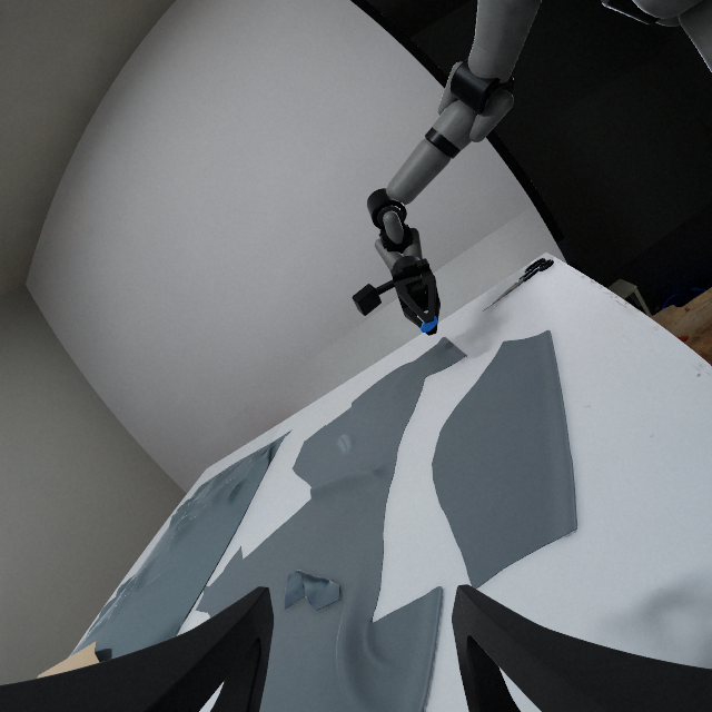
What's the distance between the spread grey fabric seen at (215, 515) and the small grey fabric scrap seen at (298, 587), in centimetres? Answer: 49.5 centimetres
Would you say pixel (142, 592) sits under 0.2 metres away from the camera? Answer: no
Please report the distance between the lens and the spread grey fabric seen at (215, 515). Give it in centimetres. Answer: 78.9 centimetres
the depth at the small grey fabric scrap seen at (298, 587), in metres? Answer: 0.392 metres
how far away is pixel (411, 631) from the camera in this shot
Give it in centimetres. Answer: 24.7 centimetres
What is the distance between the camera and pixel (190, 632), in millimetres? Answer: 47 millimetres
